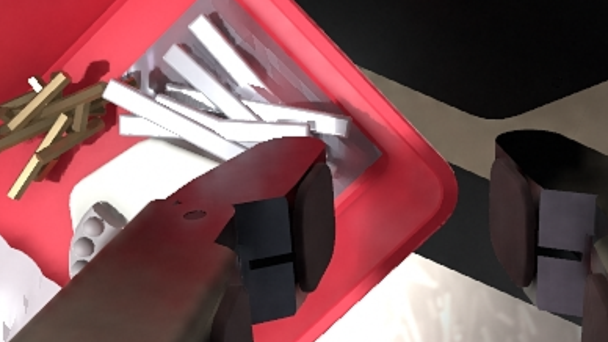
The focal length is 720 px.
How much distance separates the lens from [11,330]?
24.1 centimetres

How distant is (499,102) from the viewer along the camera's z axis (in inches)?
30.32

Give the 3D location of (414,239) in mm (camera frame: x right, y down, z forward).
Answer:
(33, 20, 213)

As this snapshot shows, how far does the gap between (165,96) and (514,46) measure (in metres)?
0.58

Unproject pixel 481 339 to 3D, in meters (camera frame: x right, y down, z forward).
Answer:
(0.071, 0.068, 0.284)

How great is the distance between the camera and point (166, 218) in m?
0.16

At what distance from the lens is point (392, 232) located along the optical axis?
0.23m

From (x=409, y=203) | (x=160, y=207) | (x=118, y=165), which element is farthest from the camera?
(x=118, y=165)

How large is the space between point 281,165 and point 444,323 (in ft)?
0.42

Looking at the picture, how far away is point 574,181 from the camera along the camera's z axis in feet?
0.55

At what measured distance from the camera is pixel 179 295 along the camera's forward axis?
0.13 m

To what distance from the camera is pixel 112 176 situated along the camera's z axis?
0.27 metres

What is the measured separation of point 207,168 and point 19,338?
0.15m

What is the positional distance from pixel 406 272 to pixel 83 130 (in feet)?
0.44

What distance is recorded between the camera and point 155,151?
0.27 m

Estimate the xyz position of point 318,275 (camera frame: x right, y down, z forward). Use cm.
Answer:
(0.4, 2.8, 19.4)

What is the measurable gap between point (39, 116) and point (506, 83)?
1.926 ft

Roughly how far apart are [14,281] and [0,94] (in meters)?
0.08

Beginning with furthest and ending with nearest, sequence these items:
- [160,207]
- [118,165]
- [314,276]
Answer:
[118,165] → [314,276] → [160,207]

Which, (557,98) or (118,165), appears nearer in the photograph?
(118,165)

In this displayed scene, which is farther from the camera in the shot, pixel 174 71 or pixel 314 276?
pixel 174 71

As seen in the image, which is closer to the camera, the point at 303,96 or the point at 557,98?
the point at 303,96

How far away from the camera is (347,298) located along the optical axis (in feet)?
0.72
